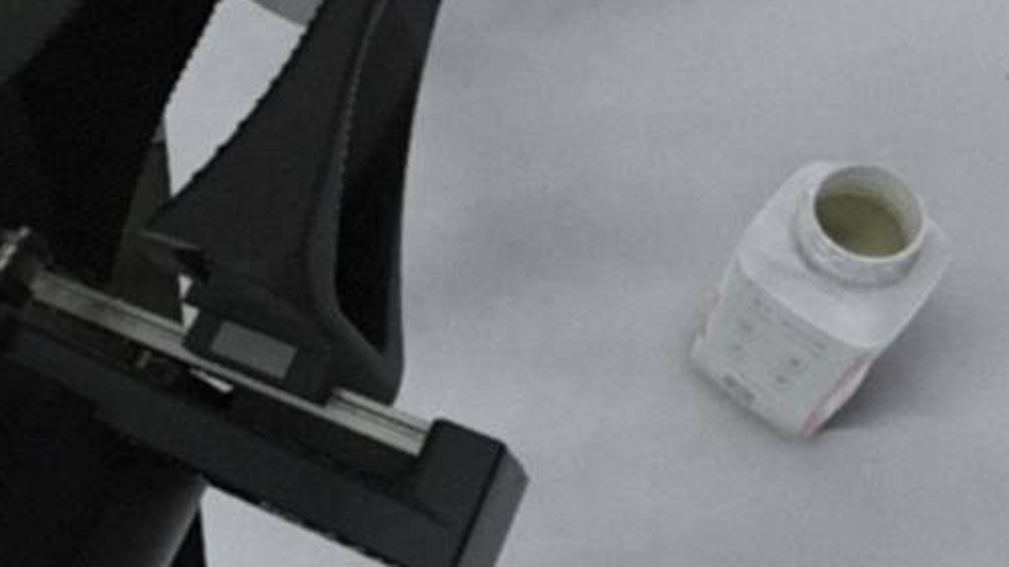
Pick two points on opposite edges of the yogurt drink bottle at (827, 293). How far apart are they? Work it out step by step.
True size ≈ 5.7 cm
Endpoints: (745, 230), (890, 342)
Size in the image = sqrt((890 - 745)^2 + (342 - 230)^2) = 183 px
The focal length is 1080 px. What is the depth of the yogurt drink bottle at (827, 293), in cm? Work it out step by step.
Depth = focal length * true size / size in the image = 1080 * 5.7 / 183 = 33.6 cm
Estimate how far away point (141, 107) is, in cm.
19.9
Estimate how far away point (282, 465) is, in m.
0.14
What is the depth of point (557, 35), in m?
0.53
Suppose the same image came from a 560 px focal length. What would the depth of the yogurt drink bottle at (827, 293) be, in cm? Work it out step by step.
Depth = focal length * true size / size in the image = 560 * 5.7 / 183 = 17.4 cm
